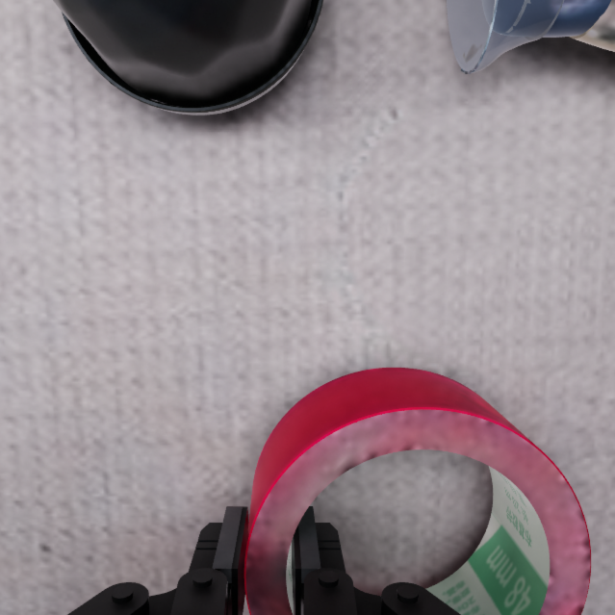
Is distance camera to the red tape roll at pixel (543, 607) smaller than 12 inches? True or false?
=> True
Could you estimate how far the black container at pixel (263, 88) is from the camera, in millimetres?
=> 182
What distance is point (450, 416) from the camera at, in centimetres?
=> 16
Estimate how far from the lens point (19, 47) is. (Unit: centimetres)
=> 19
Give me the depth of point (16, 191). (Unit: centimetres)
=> 20
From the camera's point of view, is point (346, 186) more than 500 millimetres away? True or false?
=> False
